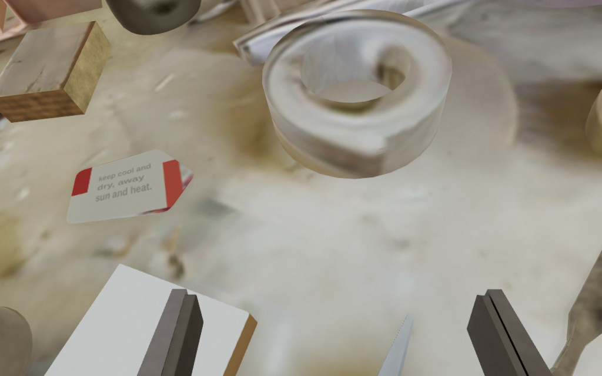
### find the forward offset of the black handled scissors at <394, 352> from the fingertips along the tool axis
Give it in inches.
1.2 in

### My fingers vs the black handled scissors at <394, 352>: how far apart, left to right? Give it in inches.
right by 1.4 in

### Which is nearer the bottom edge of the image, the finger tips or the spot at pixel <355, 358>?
the spot at pixel <355, 358>

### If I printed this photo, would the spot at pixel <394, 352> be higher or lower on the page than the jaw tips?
lower

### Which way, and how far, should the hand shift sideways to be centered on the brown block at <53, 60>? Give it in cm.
left by 22.1 cm

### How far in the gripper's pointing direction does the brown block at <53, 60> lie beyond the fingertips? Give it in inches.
10.1 in

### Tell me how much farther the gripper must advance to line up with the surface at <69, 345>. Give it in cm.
3.8 cm

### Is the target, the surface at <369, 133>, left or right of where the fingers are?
right

